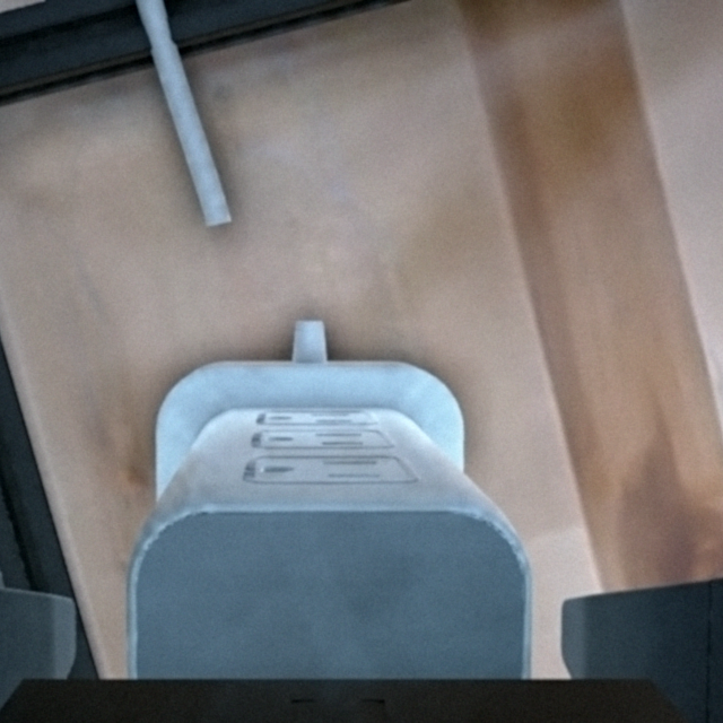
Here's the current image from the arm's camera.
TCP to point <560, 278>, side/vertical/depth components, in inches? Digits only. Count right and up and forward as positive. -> +2.9, +2.5, +4.8
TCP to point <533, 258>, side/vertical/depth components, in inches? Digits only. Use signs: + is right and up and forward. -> +2.6, +2.7, +4.8
